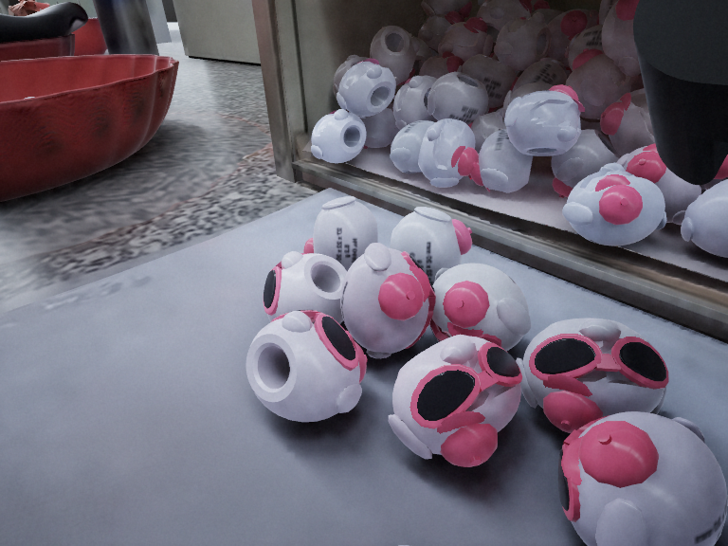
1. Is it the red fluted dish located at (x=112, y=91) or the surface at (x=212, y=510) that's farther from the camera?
the red fluted dish located at (x=112, y=91)
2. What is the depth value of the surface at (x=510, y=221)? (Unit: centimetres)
around 16.6 cm
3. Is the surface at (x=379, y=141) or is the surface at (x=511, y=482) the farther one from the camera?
the surface at (x=379, y=141)
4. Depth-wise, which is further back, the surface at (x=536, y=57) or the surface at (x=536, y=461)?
the surface at (x=536, y=57)
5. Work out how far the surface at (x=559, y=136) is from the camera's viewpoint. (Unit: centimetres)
around 15.0 cm
